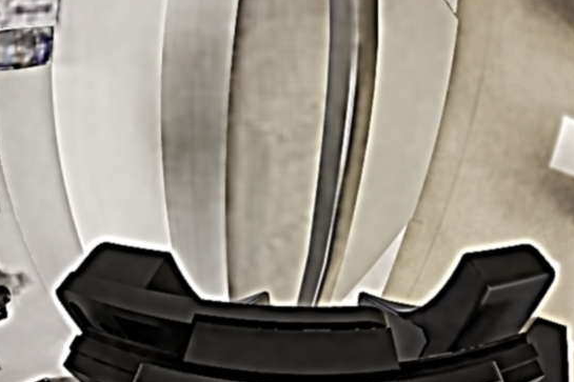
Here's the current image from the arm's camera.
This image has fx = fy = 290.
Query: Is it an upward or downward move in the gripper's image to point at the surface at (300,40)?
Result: Up.
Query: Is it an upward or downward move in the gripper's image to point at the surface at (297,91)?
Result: Up.
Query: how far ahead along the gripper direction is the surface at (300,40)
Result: 10.5 cm.
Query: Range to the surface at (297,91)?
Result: 21.3 cm.
